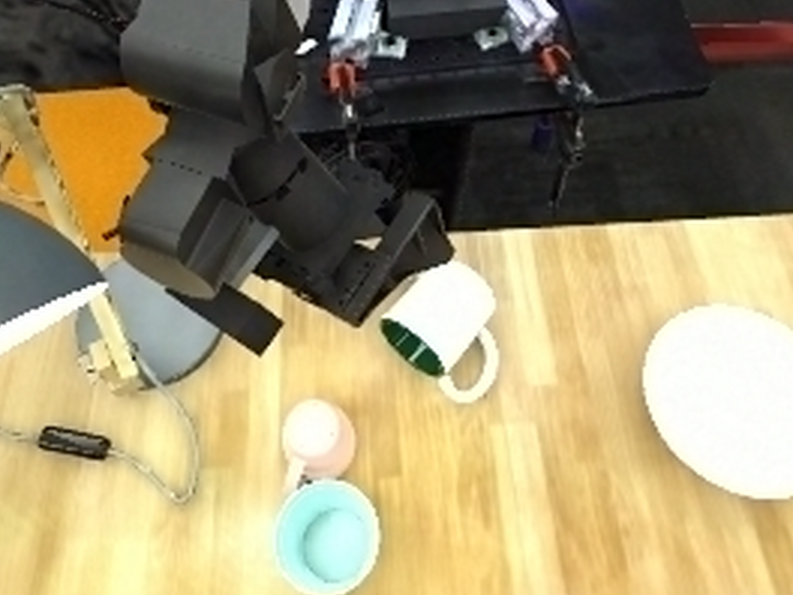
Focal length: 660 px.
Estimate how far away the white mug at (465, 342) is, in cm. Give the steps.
Actual size ≈ 11.0 cm
Edges: (411, 288), (495, 372)
Apparent size = √((495 − 411)² + (372 − 288)²) = 119 px
Depth = focal length × actual size / apparent size = 660 × 11.0 / 119 = 61.0 cm
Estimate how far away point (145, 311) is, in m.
0.631
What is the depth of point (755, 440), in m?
0.561
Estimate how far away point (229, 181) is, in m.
0.345
